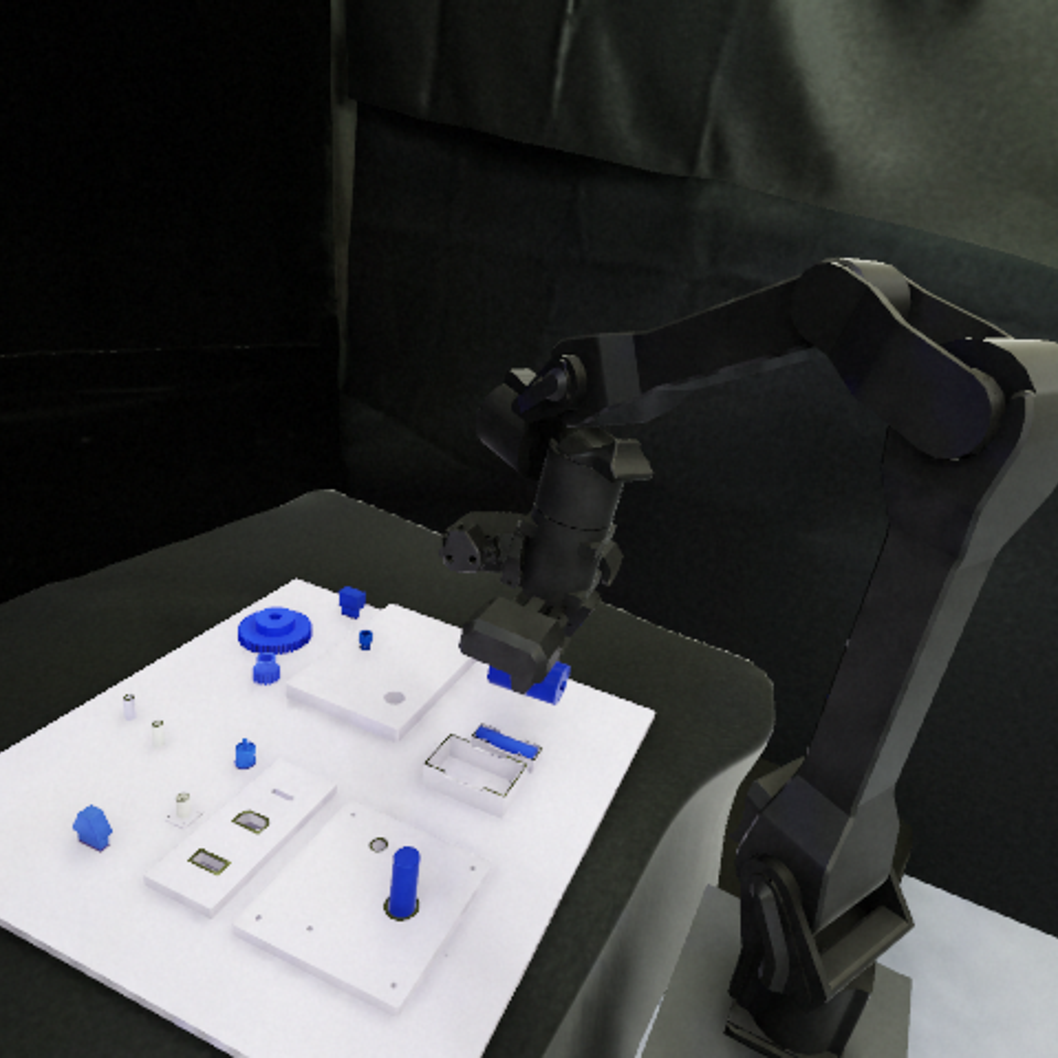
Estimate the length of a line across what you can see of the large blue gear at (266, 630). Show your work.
Physical size ≈ 6.1 cm
Endpoints: (238, 630), (312, 630)
Size in pixels = 312 - 238 = 74 px
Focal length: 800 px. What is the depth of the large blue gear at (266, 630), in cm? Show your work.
Depth = focal length * physical size / size in pixels = 800 * 6.1 / 74 = 65.9 cm
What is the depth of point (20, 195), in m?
1.033
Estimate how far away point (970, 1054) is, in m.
1.278
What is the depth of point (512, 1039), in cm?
43.5
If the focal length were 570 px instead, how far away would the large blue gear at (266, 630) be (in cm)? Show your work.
Depth = focal length * physical size / size in pixels = 570 * 6.1 / 74 = 47.0 cm
